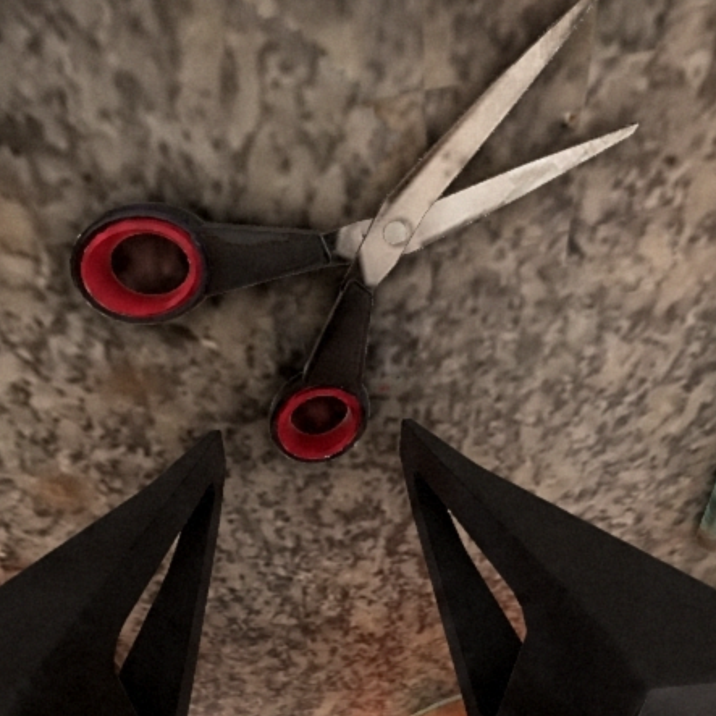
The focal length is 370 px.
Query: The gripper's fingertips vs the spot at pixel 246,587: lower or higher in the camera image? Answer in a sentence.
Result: In the camera image, the gripper's fingertips appear higher than the spot at pixel 246,587.
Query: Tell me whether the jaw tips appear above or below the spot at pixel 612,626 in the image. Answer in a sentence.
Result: The jaw tips appear above the spot at pixel 612,626 in the image.
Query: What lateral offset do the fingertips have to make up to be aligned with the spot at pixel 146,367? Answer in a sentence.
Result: The sideways correction needed to align the end effector with the spot at pixel 146,367 is 49 mm left.
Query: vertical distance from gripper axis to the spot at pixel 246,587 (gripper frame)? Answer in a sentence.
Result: Seen from the wrist camera, the spot at pixel 246,587 sits off the gripper axis vertically, at 89 mm down.
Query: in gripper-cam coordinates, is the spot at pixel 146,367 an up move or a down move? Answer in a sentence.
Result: To be aimed dead at the spot at pixel 146,367, I should move in my camera view up.
